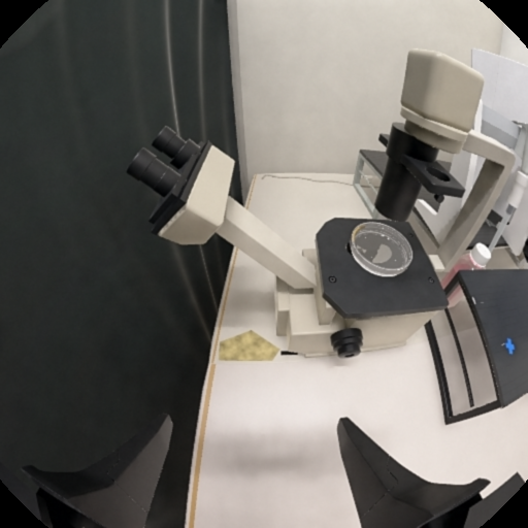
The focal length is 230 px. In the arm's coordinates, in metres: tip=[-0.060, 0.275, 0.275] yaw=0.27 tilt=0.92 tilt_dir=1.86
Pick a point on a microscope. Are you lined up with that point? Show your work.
Microscope: pixel (324, 294)
Going straight down, the gripper lands at: (264, 428)
Offset right in the image ≈ 0.075 m
Offset up in the image ≈ 0.148 m
Image right, in the arm's axes = (cos(yaw), sin(yaw)) = (cos(0.27), sin(0.27)) = (0.964, 0.267)
Image up, in the arm's axes = (-sin(yaw), cos(yaw)) = (-0.267, 0.964)
Move = offset right × image right + offset up × image up = 0.075 × (0.964, 0.267) + 0.148 × (-0.267, 0.964) = (0.033, 0.163) m
Target = tip + move = (-0.060, 0.275) + (0.033, 0.163) = (-0.027, 0.438) m
Distance to move = √(0.033² + 0.163²) = 0.166 m
Lined up (within 0.02 m)? 0.166 ≥ 0.02, so no
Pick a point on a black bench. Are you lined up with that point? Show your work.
Black bench: pixel (495, 314)
Going straight down, the gripper lands at: (264, 428)
Offset right in the image ≈ 0.375 m
Offset up in the image ≈ 0.093 m
Image right, in the arm's axes = (cos(yaw), sin(yaw)) = (cos(0.27), sin(0.27)) = (0.964, 0.267)
Image up, in the arm's axes = (-sin(yaw), cos(yaw)) = (-0.267, 0.964)
Move = offset right × image right + offset up × image up = 0.375 × (0.964, 0.267) + 0.093 × (-0.267, 0.964) = (0.337, 0.190) m
Target = tip + move = (-0.060, 0.275) + (0.337, 0.190) = (0.277, 0.465) m
Distance to move = √(0.337² + 0.190²) = 0.387 m
Lined up (within 0.02 m)? 0.387 ≥ 0.02, so no
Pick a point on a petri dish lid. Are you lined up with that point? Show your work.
Petri dish lid: pixel (393, 250)
Going straight down, the gripper lands at: (264, 428)
Offset right in the image ≈ 0.181 m
Offset up in the image ≈ 0.199 m
Image right, in the arm's axes = (cos(yaw), sin(yaw)) = (cos(0.27), sin(0.27)) = (0.964, 0.267)
Image up, in the arm's axes = (-sin(yaw), cos(yaw)) = (-0.267, 0.964)
Move = offset right × image right + offset up × image up = 0.181 × (0.964, 0.267) + 0.199 × (-0.267, 0.964) = (0.121, 0.240) m
Target = tip + move = (-0.060, 0.275) + (0.121, 0.240) = (0.061, 0.515) m
Distance to move = √(0.121² + 0.240²) = 0.269 m
Lined up (within 0.02 m)? 0.269 ≥ 0.02, so no
